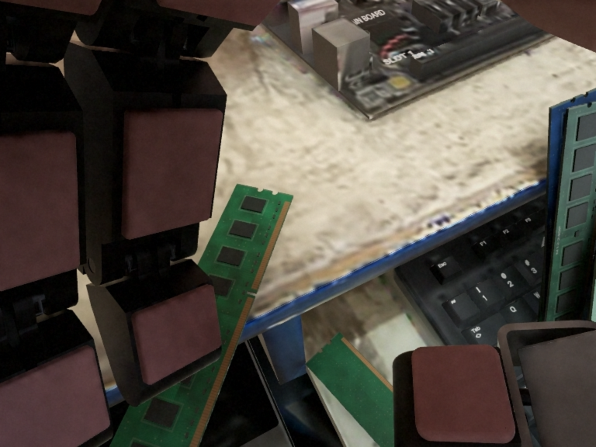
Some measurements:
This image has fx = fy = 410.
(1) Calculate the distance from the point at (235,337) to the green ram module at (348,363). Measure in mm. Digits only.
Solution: 117
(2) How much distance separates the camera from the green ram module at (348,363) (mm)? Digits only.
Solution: 255
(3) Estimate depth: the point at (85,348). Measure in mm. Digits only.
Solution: 90
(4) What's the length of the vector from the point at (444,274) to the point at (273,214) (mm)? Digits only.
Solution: 128
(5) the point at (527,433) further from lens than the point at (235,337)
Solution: Nope.
